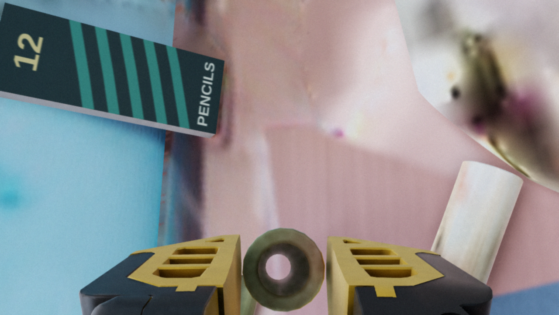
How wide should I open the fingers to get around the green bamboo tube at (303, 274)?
approximately 2.2 centimeters
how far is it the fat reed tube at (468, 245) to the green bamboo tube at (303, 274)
approximately 12.5 centimeters
